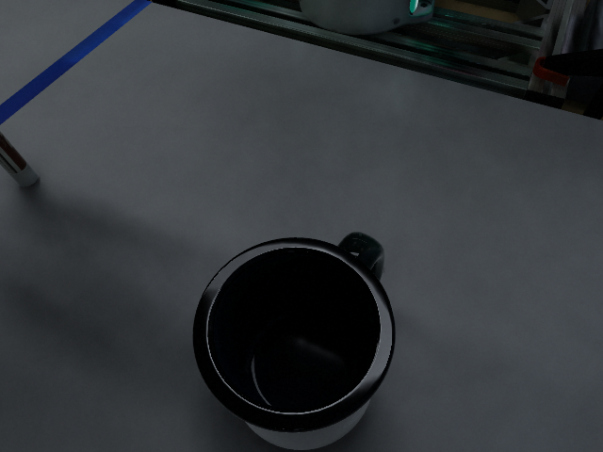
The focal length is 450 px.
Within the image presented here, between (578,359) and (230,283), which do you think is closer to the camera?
(230,283)

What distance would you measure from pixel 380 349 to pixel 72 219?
0.975ft

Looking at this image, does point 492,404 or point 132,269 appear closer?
point 492,404

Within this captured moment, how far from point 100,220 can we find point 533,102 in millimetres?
432

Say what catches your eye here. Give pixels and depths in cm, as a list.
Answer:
- dark mug (317, 337): 30.5 cm

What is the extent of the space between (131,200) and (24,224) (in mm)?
89

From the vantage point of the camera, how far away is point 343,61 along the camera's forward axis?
1.626 feet

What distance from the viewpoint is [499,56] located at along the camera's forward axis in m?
0.512

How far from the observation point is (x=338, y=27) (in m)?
0.509

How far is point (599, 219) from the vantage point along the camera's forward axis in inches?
14.26

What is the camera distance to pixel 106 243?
1.227 feet

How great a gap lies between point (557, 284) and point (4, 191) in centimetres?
47.2

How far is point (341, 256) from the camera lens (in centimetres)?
24.8

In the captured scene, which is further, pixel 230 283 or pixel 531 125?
pixel 531 125

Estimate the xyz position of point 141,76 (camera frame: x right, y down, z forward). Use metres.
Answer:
(-0.173, -0.163, 0.495)

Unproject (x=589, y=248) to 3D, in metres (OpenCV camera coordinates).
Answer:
(0.231, 0.018, 0.348)

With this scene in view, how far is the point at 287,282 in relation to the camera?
0.923ft

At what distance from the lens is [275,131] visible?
1.439 feet
